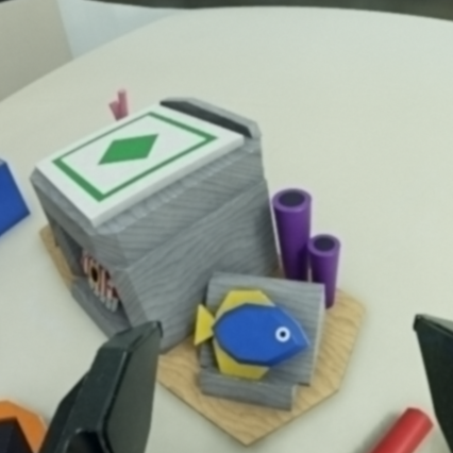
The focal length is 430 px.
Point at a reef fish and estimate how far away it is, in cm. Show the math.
Location: (254, 341)
Edges: (225, 299), (268, 368)
Size in pixels = √((268 − 225)² + (368 − 299)²) = 81 px
True size ≈ 4.5 cm
Depth = focal length × true size / size in pixels = 430 × 4.5 / 81 = 23.9 cm
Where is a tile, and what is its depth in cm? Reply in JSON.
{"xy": [145, 139], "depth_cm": 26.3}
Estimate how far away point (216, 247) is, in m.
0.257
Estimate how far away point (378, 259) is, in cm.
31.6
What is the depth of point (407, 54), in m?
0.682
